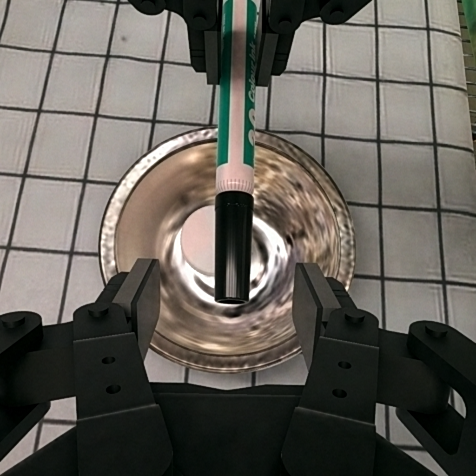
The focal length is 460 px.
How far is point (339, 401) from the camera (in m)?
0.08
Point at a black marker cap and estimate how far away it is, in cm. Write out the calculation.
Location: (230, 247)
Endpoints: (230, 304), (234, 190)
Size in the image = √((234 - 230)² + (304 - 190)²) = 114 px
Physical size ≈ 4.6 cm
Distance from the camera = focal length · physical size / size in the image = 460 · 4.6 / 114 = 18.6 cm
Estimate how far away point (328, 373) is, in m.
0.08
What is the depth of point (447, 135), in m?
0.32
